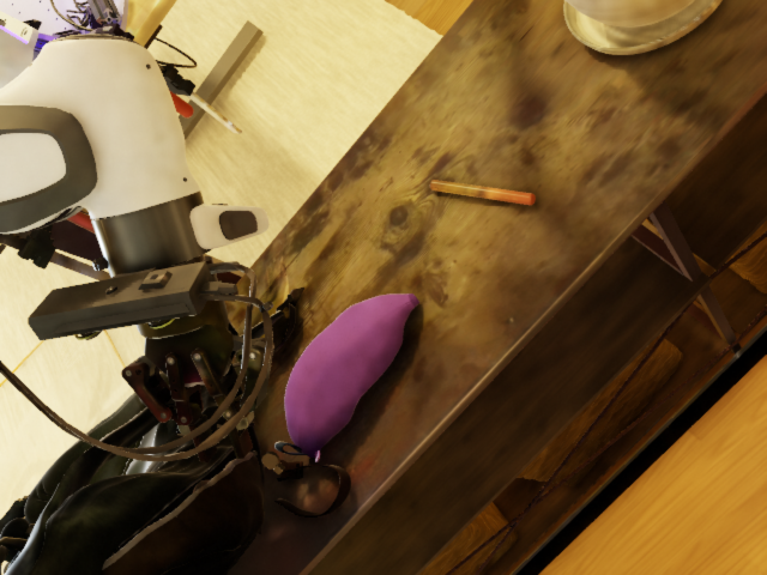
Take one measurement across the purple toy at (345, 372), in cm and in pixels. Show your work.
Real size ~ 8.2 cm
Opposite edges: (308, 345), (368, 389)
Size in the image = sqrt((368 - 308)**2 + (389 - 345)**2) = 74 px
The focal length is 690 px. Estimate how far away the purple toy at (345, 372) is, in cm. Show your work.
Distance from the camera = focal length * real size / size in the image = 690 * 8.2 / 74 = 76.5 cm
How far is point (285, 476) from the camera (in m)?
0.765
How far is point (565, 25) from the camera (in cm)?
75.2
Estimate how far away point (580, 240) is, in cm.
67.0
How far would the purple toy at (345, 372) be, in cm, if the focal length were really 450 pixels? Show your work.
Distance from the camera = focal length * real size / size in the image = 450 * 8.2 / 74 = 49.9 cm
